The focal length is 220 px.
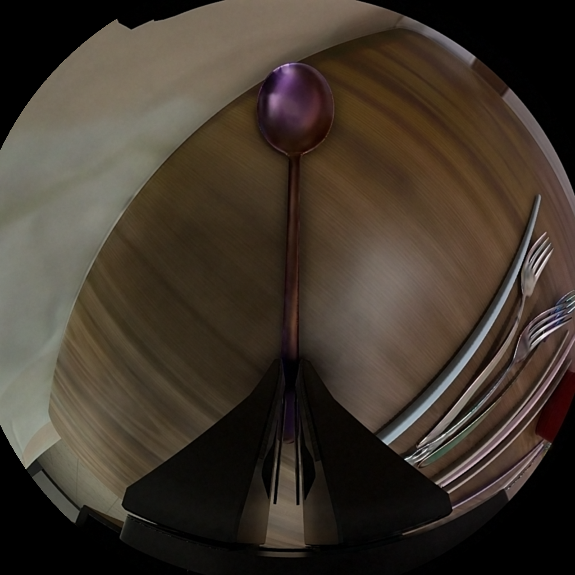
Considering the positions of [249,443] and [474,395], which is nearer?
[249,443]

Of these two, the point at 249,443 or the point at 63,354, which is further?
the point at 63,354

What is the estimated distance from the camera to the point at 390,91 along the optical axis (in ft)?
0.286

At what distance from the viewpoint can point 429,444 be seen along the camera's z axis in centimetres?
9.1

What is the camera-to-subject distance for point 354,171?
9.2 centimetres

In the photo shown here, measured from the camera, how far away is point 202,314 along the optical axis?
0.323ft

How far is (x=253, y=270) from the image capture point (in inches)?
3.79

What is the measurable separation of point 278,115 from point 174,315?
0.375 feet

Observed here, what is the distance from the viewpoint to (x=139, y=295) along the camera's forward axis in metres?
0.100

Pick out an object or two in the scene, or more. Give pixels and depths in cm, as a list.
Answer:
- dark purple spoon (295, 127): 9.0 cm
- silver fork (520, 348): 8.8 cm
- rainbow fork (469, 429): 9.2 cm
- beige chopstick (468, 455): 9.2 cm
- pale blue chopstick (455, 366): 8.8 cm

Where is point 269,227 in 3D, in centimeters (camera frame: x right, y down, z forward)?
(-0.8, -2.7, 9.5)

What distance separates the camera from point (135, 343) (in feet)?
0.332

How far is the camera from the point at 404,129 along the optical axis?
8.9 centimetres

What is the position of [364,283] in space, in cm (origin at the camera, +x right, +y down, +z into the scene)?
(3.4, -0.2, 9.4)

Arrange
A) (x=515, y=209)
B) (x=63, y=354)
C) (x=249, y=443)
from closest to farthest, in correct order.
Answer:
(x=249, y=443)
(x=515, y=209)
(x=63, y=354)

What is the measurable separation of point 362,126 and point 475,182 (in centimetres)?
7.8

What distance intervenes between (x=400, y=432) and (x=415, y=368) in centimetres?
3.7

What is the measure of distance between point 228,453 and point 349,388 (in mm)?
77
